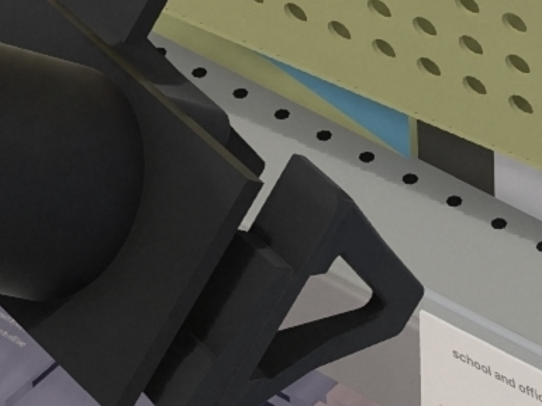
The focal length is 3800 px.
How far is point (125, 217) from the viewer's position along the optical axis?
876mm

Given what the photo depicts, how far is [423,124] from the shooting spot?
46.22 inches

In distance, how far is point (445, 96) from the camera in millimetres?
1103

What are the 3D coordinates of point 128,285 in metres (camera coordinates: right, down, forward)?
(-0.033, 0.019, 0.876)

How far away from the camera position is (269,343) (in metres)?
0.888

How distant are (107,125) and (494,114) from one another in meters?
0.245

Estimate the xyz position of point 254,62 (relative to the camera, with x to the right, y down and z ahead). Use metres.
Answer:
(-0.005, -0.045, 1.211)

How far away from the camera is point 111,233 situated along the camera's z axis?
2.870 feet

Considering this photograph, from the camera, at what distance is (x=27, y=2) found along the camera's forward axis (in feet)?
2.993

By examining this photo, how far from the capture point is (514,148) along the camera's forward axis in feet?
3.610

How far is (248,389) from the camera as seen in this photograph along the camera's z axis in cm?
89.5

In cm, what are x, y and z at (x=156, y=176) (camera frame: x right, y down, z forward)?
(-2.6, -0.6, 87.6)

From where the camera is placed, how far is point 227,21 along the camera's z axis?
1.144 m
